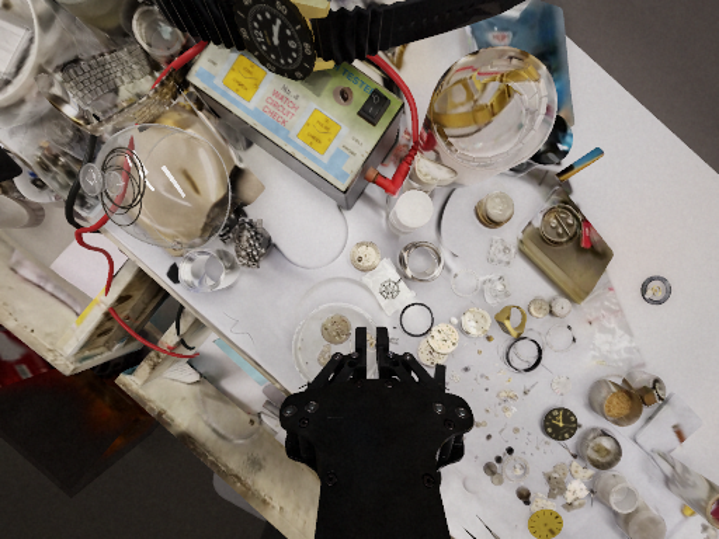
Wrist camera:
Next: the clear dome at (142,171) or the gold watch dial at (542,518), which is closer to the camera? Format: JSON
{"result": "clear dome"}
Give the depth of the watch tester box at (339,132) relative to the camera. Report lengths in cm. Format: JSON
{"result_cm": 17}
Need depth of the olive tray at (582,251) from the camera. Report lengths in cm. Format: JSON
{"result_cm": 21}
How far away from the viewer does the surface at (59,62) sit, in cm? Format: JSON
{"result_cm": 20}
